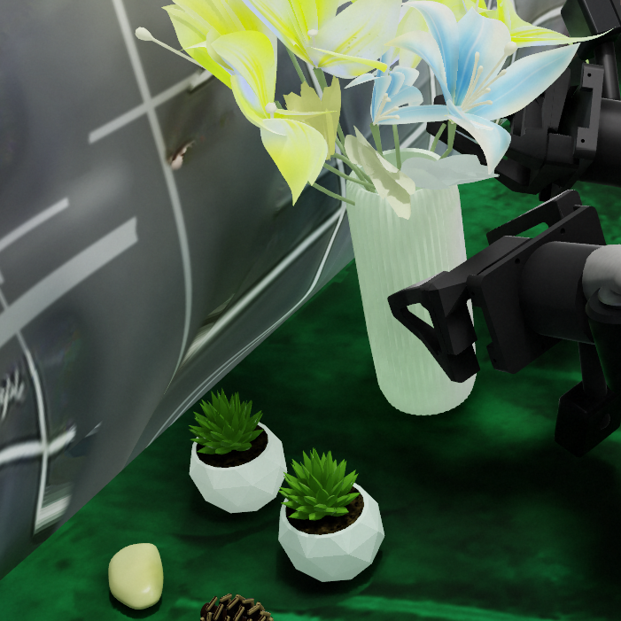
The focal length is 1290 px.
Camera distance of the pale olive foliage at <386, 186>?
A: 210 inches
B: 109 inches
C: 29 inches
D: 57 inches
C
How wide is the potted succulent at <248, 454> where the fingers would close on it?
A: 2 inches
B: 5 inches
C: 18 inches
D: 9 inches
A
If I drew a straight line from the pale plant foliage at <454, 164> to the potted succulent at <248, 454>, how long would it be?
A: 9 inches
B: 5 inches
A
